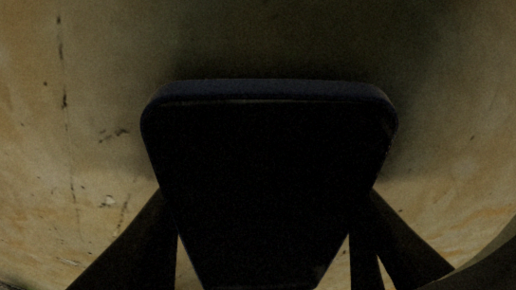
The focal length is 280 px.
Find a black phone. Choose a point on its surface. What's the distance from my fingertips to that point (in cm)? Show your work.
Where the fingertips would meet: pixel (266, 197), depth ≈ 10.8 cm
Black phone: pixel (272, 172), depth ≈ 8.2 cm
Forward = object depth − fingertip depth = 8.2 − 10.8 = -2.6 cm
Right of the fingertips ≈ 0.1 cm
Down from the fingertips ≈ -1.1 cm
Total distance = √(forward² + right² + down²) = √((-2.6)² + 0.1² + (-1.1)²) = 2.8 cm
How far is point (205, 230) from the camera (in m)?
0.107
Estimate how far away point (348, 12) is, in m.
0.067
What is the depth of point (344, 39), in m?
0.072
